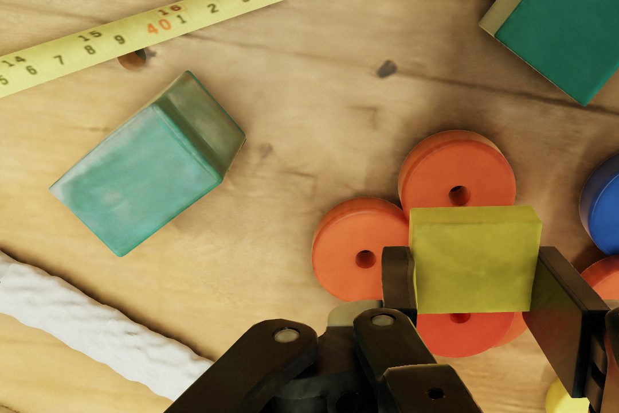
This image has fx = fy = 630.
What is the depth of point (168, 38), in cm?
18.8
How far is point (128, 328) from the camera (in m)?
0.22
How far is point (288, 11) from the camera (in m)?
0.19
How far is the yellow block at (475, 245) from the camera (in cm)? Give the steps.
Real size ≈ 2.8 cm
Endpoints: (474, 206), (477, 312)
Size in pixels = √((477 - 474)² + (312 - 206)²) = 106 px
Distance from the camera = focal length × real size / size in pixels = 630 × 2.8 / 106 = 16.6 cm
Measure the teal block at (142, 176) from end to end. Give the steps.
Real size ≈ 5.3 cm
Endpoints: (84, 224), (224, 109)
Size in pixels = √((224 - 84)² + (224 - 109)²) = 181 px
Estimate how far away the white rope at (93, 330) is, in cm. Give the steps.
Real size ≈ 1.7 cm
Endpoints: (82, 352), (107, 305)
Size in pixels = √((107 - 82)² + (352 - 305)²) = 53 px
Distance from the camera = focal length × real size / size in pixels = 630 × 1.7 / 53 = 20.2 cm
